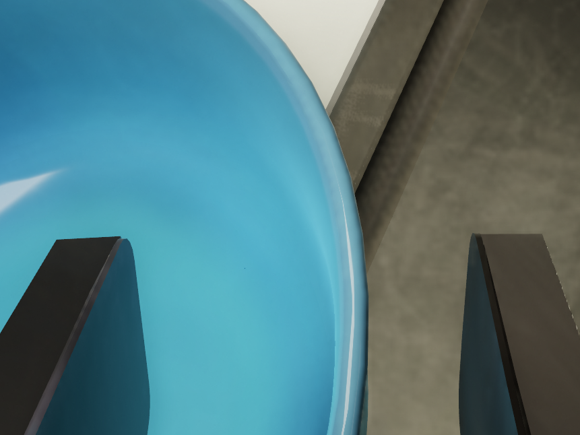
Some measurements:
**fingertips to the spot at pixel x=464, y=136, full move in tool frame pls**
right by 2.6 cm, then down by 1.9 cm, then forward by 9.1 cm

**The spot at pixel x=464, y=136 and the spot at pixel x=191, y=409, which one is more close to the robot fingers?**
the spot at pixel x=191, y=409

